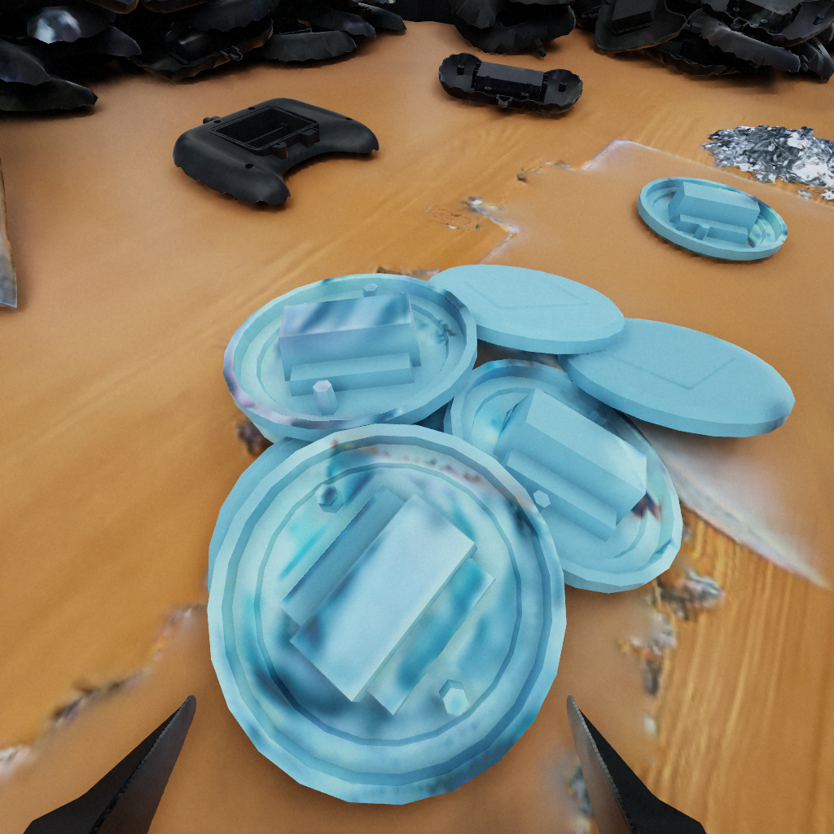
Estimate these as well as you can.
side-to-side offset of the shell near column 526, row 96 from fingertips
(A) 9.8 centimeters right
(B) 9.8 centimeters left
-> (A)
What is the forward (approach-axis) distance from the jaw tips to the shell near column 526, row 96?
(A) 36.9 centimeters
(B) 18.4 centimeters
-> (A)
Along the approach axis only, how far from the fingertips to the black controller back shell near column 232, row 162?
(A) 92.9 centimeters
(B) 45.0 centimeters
(C) 191.6 centimeters
(D) 21.8 centimeters
-> (D)
Operator check: the black controller back shell near column 232, row 162 left or right of TCP?
(A) right
(B) left
-> (B)
Is the spot at column 300, row 526 right of the gripper or left of it?
(A) right
(B) left
-> (B)
For alignment with the spot at column 401, row 279, what lateral step should the arm take?
-> 0.2 centimeters right.
